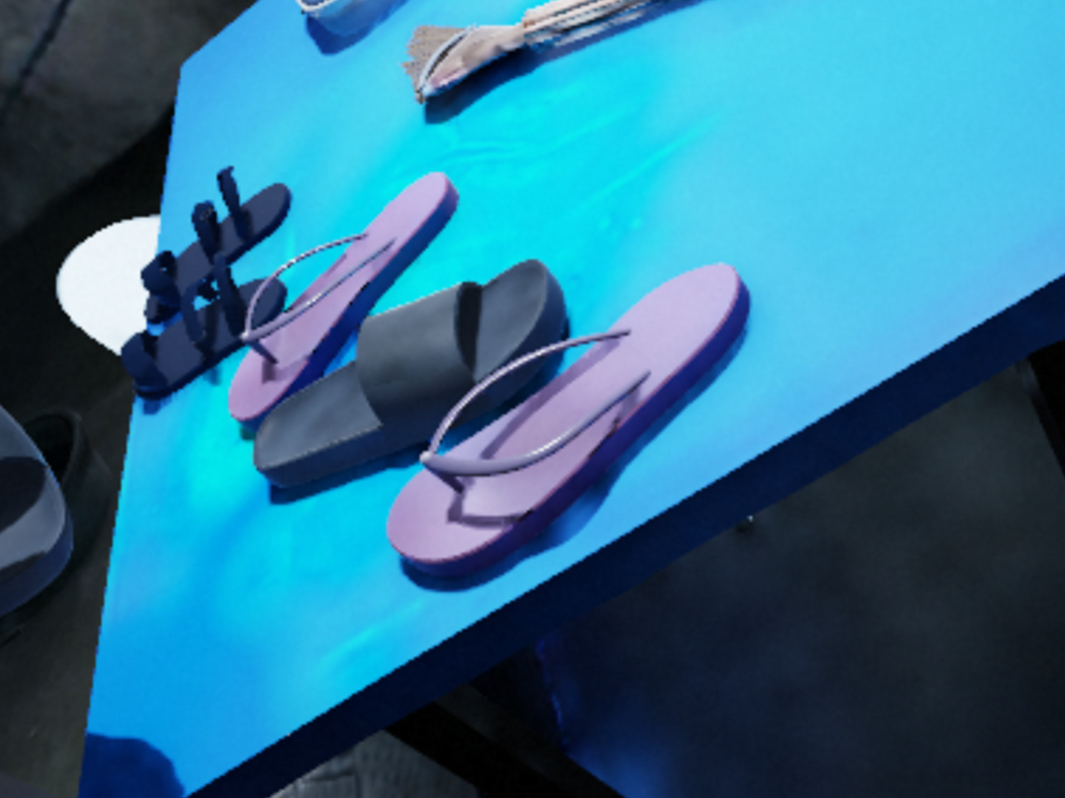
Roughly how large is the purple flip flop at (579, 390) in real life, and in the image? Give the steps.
Actual size ≈ 24.6 cm
Opposite edges: (405, 560), (708, 265)
Apparent size = sqrt((708 - 405)^2 + (560 - 265)^2) = 423 px
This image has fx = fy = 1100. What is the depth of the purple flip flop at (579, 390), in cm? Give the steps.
Depth = focal length * actual size / apparent size = 1100 * 24.6 / 423 = 64.0 cm
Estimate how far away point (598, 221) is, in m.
0.77
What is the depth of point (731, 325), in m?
0.61
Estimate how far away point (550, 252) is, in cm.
77.8
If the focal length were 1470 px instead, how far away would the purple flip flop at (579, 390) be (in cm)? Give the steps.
Depth = focal length * actual size / apparent size = 1470 * 24.6 / 423 = 85.5 cm
